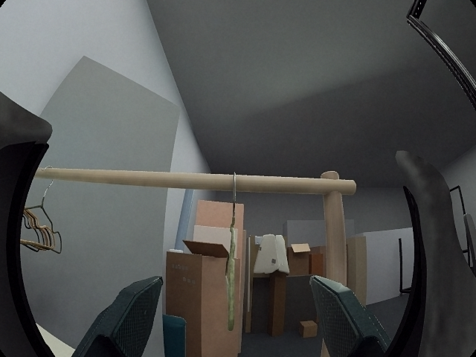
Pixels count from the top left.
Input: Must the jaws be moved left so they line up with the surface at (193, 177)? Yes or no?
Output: yes
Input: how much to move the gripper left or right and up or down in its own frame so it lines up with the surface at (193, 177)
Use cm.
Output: 6.4 centimetres left, then 2.8 centimetres up
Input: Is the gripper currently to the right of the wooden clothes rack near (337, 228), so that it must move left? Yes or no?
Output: no
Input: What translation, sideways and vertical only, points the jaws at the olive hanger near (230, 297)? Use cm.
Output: 0.3 centimetres left, then 2.5 centimetres down
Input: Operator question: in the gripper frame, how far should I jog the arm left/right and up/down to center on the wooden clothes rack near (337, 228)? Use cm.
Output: 14.6 centimetres right, then 4.2 centimetres down
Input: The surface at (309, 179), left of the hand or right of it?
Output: right
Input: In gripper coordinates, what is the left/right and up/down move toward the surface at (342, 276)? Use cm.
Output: 14.9 centimetres right, then 10.2 centimetres down
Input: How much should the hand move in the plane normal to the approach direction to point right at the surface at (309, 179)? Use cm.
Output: 10.9 centimetres right, then 2.5 centimetres up
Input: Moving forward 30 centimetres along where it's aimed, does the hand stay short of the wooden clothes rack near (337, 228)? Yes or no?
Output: no
